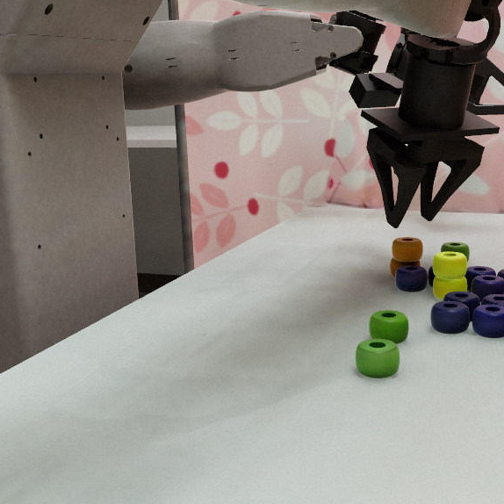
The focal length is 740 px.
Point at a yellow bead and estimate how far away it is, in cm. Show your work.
Pixel: (449, 262)
Opposite edges: (432, 265), (467, 265)
Span in the image = 467 − 432 = 35 px
True span ≈ 2.8 cm
Distance from the camera = focal length × true span ÷ span in the image = 740 × 2.8 ÷ 35 = 59.2 cm
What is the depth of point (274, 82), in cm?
87.1
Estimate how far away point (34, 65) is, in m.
0.586
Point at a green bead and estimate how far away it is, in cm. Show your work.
Pixel: (382, 320)
Opposite edges: (368, 321), (408, 330)
Span in the image = √((408 − 368)² + (330 − 321)²) = 41 px
True span ≈ 2.9 cm
Distance from the camera = focal length × true span ÷ span in the image = 740 × 2.9 ÷ 41 = 52.3 cm
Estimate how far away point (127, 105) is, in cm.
93.3
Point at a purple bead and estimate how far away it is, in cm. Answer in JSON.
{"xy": [485, 322], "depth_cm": 53.2}
